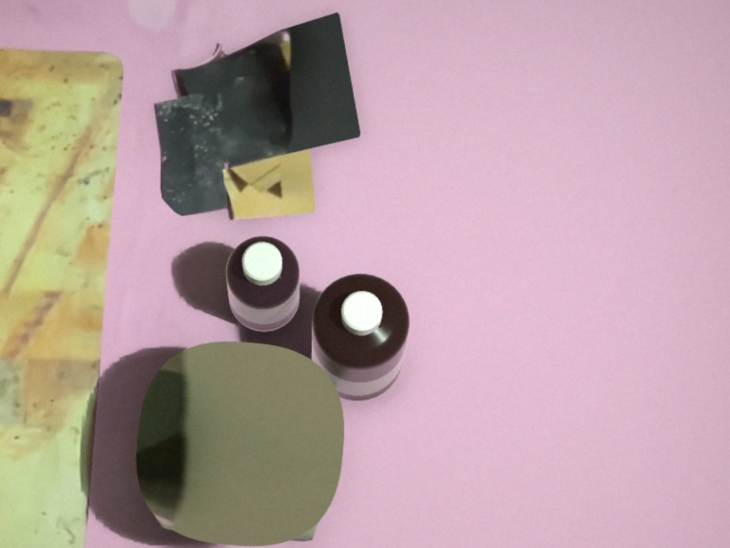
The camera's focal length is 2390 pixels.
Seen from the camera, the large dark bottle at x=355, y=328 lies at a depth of 1.105 metres.
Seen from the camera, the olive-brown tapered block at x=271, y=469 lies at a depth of 1.123 metres.
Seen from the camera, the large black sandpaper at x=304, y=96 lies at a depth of 1.231 metres.
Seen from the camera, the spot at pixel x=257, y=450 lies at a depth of 1.125 metres.
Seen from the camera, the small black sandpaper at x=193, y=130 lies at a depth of 1.225 metres.
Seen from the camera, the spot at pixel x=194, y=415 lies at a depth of 1.128 metres.
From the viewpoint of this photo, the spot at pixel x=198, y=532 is 1.114 metres away.
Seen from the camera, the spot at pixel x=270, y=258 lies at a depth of 1.134 metres.
